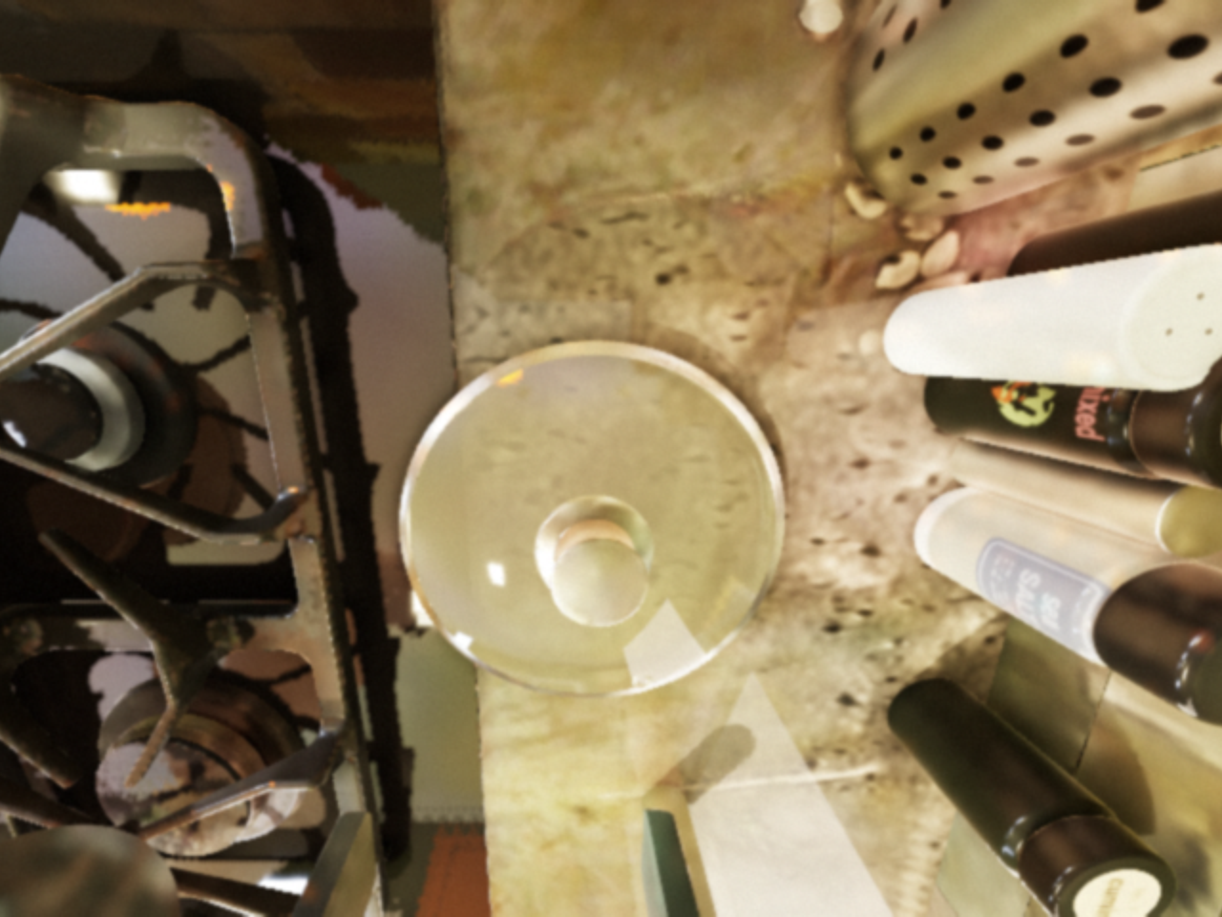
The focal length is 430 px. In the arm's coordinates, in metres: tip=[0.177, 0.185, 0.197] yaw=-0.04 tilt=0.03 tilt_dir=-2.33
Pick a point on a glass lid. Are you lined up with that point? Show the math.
Glass lid: pixel (550, 453)
Spot straight below the gripper: (539, 588)
Offset right in the image ≈ 0.005 m
Offset up in the image ≈ 0.066 m
Image right, in the arm's axes = (cos(yaw), sin(yaw)) = (cos(-0.04), sin(-0.04)) = (0.999, -0.040)
Image up, in the arm's axes = (-sin(yaw), cos(yaw)) = (0.040, 0.999)
Move = offset right × image right + offset up × image up = 0.005 × (0.999, -0.040) + 0.066 × (0.040, 0.999) = (0.008, 0.066) m
Target = tip + move = (0.177, 0.185) + (0.008, 0.066) = (0.185, 0.251) m
Distance to move = √(0.008² + 0.066²) = 0.066 m
Lined up (within 0.02 m)? 0.066 ≥ 0.02, so no
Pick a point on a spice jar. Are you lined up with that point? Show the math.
Spice jar: pixel (1012, 554)
Spot straight below the gripper: (539, 588)
Offset right in the image ≈ 0.196 m
Offset up in the image ≈ 0.030 m
Image right, in the arm's axes = (cos(yaw), sin(yaw)) = (cos(-0.04), sin(-0.04)) = (0.999, -0.040)
Image up, in the arm's axes = (-sin(yaw), cos(yaw)) = (0.040, 0.999)
Move = offset right × image right + offset up × image up = 0.196 × (0.999, -0.040) + 0.030 × (0.040, 0.999) = (0.197, 0.022) m
Target = tip + move = (0.177, 0.185) + (0.197, 0.022) = (0.374, 0.207) m
Distance to move = √(0.197² + 0.022²) = 0.198 m
Lined up (within 0.02 m)? 0.198 ≥ 0.02, so no
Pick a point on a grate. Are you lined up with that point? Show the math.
Grate: pixel (184, 637)
Spot straight below the gripper: (539, 588)
Offset right in the image ≈ -0.162 m
Offset up in the image ≈ -0.014 m
Image right, in the arm's axes = (cos(yaw), sin(yaw)) = (cos(-0.04), sin(-0.04)) = (0.999, -0.040)
Image up, in the arm's axes = (-sin(yaw), cos(yaw)) = (0.040, 0.999)
Move = offset right × image right + offset up × image up = -0.162 × (0.999, -0.040) + (-0.014) × (0.040, 0.999) = (-0.162, -0.008) m
Target = tip + move = (0.177, 0.185) + (-0.162, -0.008) = (0.015, 0.177) m
Distance to move = √((-0.162)² + (-0.008)²) = 0.162 m
Lined up (within 0.02 m)? 0.162 ≥ 0.02, so no
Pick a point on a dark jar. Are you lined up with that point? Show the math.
Dark jar: pixel (963, 763)
Spot straight below the gripper: (539, 588)
Offset right in the image ≈ 0.204 m
Offset up in the image ≈ -0.082 m
Image right, in the arm's axes = (cos(yaw), sin(yaw)) = (cos(-0.04), sin(-0.04)) = (0.999, -0.040)
Image up, in the arm's axes = (-sin(yaw), cos(yaw)) = (0.040, 0.999)
Move = offset right × image right + offset up × image up = 0.204 × (0.999, -0.040) + (-0.082) × (0.040, 0.999) = (0.201, -0.090) m
Target = tip + move = (0.177, 0.185) + (0.201, -0.090) = (0.378, 0.095) m
Distance to move = √(0.201² + (-0.090)²) = 0.220 m
Lined up (within 0.02 m)? 0.220 ≥ 0.02, so no
